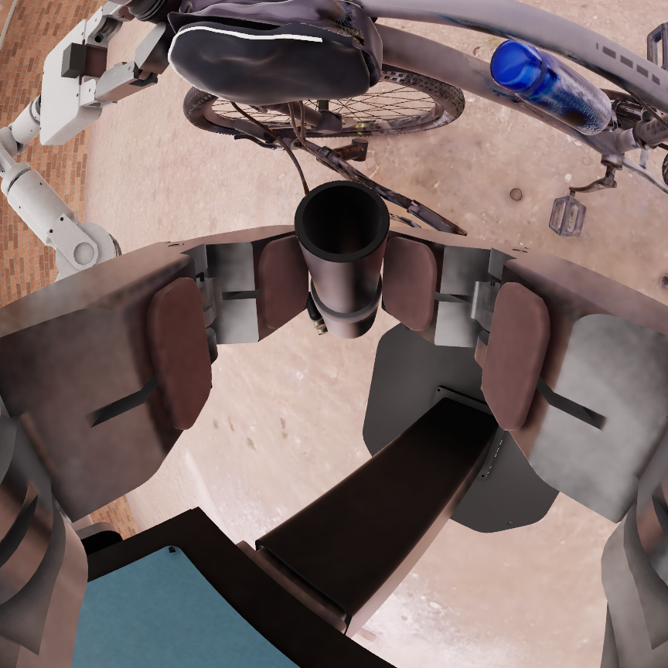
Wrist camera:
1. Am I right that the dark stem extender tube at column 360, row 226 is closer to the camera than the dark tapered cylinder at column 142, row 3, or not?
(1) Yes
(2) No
1
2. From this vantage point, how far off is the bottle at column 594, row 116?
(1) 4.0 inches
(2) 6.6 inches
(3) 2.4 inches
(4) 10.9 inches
4
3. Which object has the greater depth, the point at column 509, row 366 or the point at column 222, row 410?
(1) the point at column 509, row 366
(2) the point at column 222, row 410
2
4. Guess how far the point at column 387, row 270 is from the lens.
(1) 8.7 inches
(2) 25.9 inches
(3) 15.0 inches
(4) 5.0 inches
4
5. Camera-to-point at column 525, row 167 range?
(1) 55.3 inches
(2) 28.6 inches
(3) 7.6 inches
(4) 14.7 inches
2
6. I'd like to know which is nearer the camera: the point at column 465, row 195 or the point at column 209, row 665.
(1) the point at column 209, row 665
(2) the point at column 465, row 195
1
